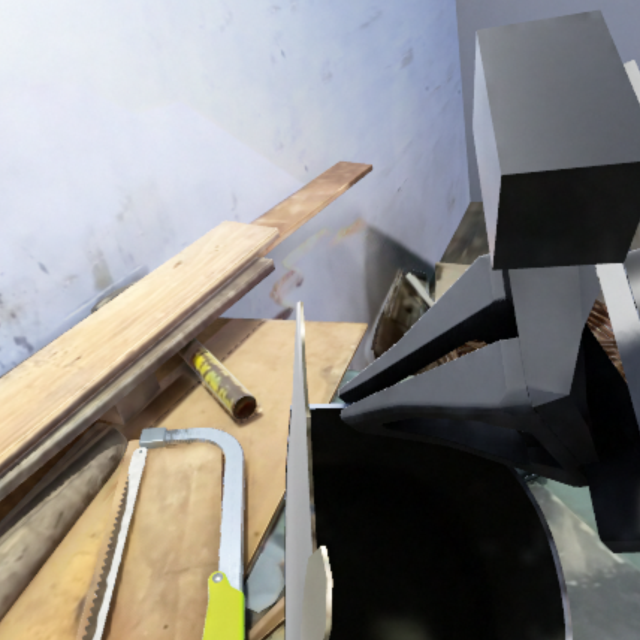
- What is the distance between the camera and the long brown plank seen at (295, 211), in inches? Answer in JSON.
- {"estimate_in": 39.7}
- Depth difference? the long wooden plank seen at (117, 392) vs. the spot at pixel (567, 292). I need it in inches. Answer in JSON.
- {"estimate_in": 13.4}
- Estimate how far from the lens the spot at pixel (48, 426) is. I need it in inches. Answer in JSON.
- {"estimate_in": 17.8}
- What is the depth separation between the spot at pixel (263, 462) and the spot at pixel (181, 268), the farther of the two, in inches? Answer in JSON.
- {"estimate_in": 7.3}
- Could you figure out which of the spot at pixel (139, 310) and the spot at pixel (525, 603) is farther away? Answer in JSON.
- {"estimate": "spot at pixel (139, 310)"}
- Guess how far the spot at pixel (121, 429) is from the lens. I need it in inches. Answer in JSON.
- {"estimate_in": 21.6}
